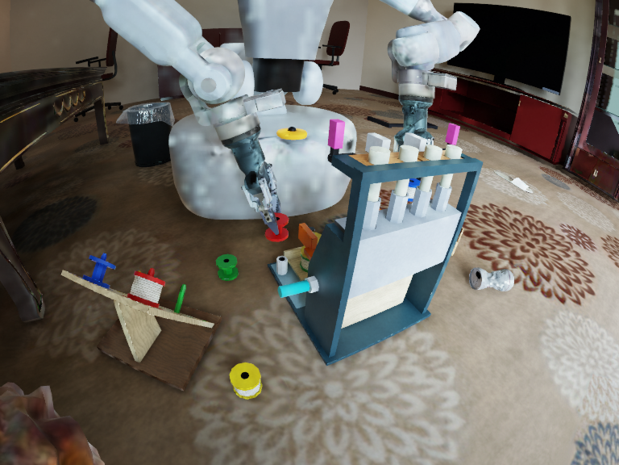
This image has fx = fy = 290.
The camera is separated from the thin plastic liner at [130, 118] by 39.7in.
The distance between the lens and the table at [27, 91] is 16.9in.
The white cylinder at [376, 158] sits 12.0in from the camera.
